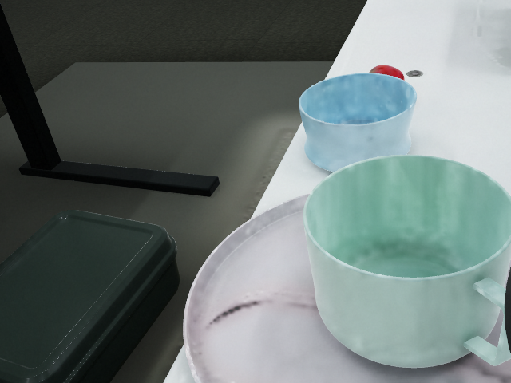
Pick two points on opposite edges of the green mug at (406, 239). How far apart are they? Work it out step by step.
True size ≈ 14.5 cm
Edges: (406, 154), (406, 367)
Size in pixels = 367 - 154 = 213 px
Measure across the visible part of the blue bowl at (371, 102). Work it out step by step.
True size ≈ 10.2 cm
Edges: (304, 127), (413, 113)
Size in pixels = √((413 - 304)² + (127 - 113)²) = 110 px
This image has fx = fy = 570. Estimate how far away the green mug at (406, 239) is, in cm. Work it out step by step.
Depth = focal length · true size / size in pixels = 570 · 14.5 / 213 = 38.8 cm
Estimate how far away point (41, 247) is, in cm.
124.2
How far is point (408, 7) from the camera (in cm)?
91.8
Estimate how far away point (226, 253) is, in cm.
47.1
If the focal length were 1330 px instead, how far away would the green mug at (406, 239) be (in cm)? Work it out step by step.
Depth = focal length · true size / size in pixels = 1330 · 14.5 / 213 = 90.5 cm
